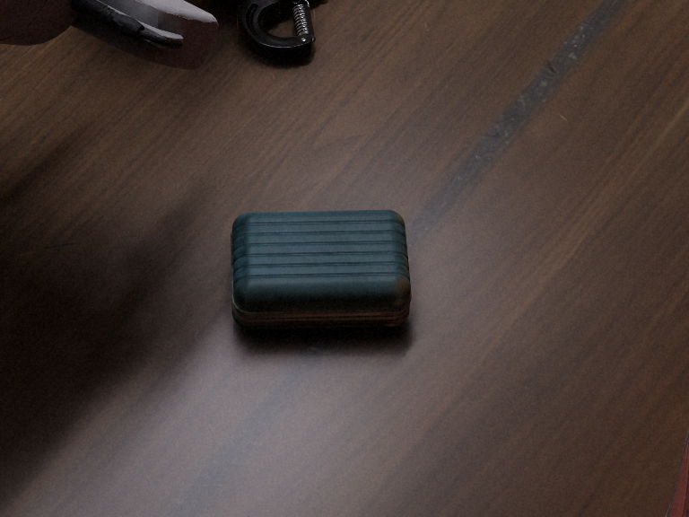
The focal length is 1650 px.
> Identify the one closer to the camera: the black grip strengthener @ <266, 10> or the teal case @ <360, 270>.
[A] the teal case [B] the black grip strengthener
[A]
> Is the spot at <178, 498> nearer to the camera than the spot at <543, 141>, or the other way round?
[A] the spot at <543, 141> [B] the spot at <178, 498>
[B]
> I'd like the distance from the camera to the spot at <578, 96>.
[A] 49.3 in [B] 70.7 in [C] 145.2 in [D] 101.3 in
[A]
